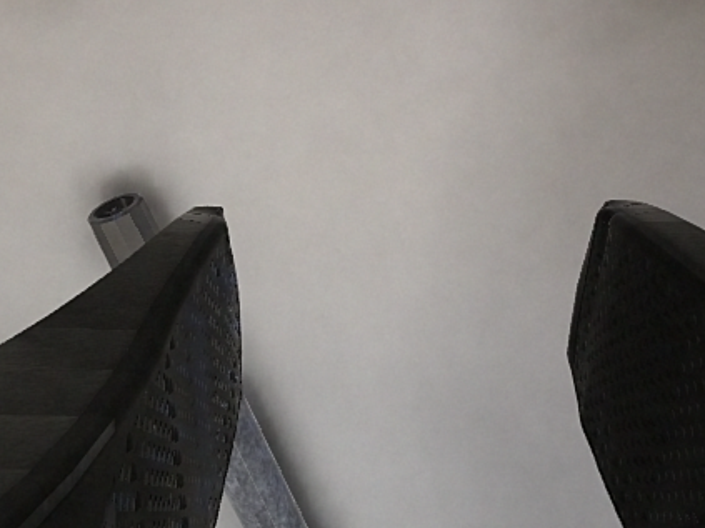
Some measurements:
closest to lens, the spot at (39, 185) or the spot at (660, 382):
the spot at (660, 382)
camera-to-spot at (569, 285) distance:
19 cm
distance from camera to the spot at (677, 252):
7 cm
the spot at (660, 382) to the spot at (349, 303) dist:
12 cm
camera-to-spot at (315, 132) distance:
17 cm
